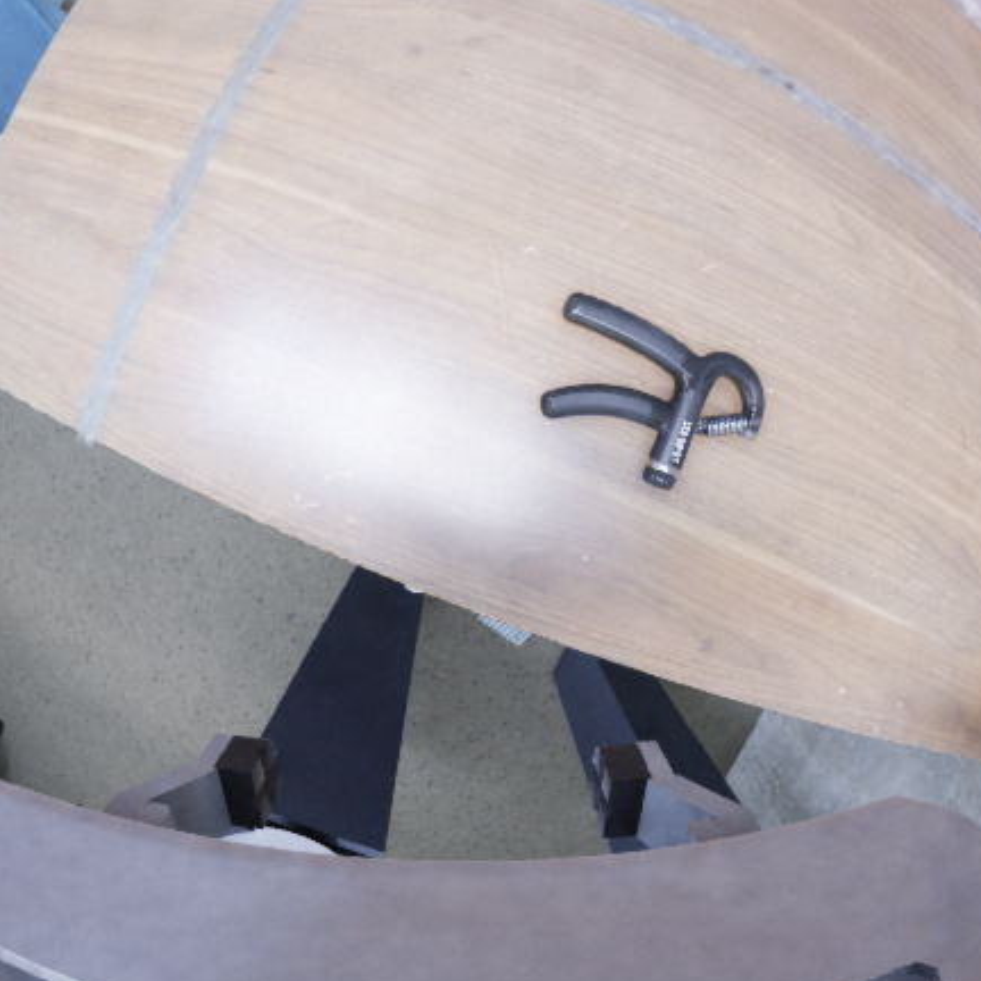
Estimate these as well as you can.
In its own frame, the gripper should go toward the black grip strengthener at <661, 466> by thirteen centimetres right and four centimetres up.
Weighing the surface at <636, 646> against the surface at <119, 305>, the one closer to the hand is the surface at <636, 646>.
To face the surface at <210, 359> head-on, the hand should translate seventeen centimetres left and eleven centimetres up.
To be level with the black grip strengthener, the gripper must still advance twenty-four centimetres.
